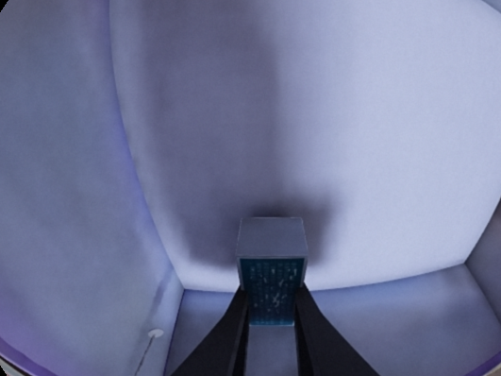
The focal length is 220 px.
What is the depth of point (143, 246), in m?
0.12
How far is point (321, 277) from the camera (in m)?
0.16
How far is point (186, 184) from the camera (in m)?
0.12
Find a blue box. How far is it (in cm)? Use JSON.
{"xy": [261, 264], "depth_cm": 9.3}
